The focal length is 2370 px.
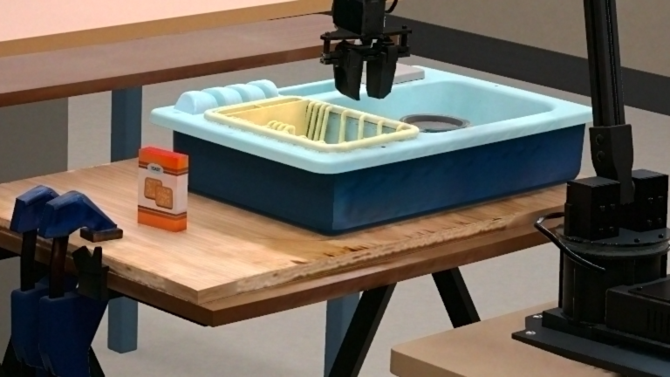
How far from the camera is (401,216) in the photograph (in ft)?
7.380

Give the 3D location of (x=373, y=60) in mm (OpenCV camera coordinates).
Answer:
(37, -123, 2286)

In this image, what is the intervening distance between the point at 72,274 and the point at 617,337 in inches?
20.00

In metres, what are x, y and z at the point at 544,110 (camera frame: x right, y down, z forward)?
(0.215, -0.080, 2.427)

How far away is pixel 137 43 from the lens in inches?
101.16

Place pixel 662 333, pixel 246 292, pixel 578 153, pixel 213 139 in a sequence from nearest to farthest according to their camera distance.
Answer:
pixel 662 333 → pixel 246 292 → pixel 213 139 → pixel 578 153

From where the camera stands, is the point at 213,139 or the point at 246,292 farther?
the point at 213,139

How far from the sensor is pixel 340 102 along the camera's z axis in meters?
2.407

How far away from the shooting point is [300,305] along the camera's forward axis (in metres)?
2.087

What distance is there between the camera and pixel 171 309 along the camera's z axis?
2.058 metres

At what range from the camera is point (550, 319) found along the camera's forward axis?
2034 mm

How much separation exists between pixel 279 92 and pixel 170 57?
0.147 metres

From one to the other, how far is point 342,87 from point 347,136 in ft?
0.209

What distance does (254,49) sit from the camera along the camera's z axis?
2563mm

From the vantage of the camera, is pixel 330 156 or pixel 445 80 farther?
pixel 445 80

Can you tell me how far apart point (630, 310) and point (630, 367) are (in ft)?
0.194

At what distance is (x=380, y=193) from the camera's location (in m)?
2.218
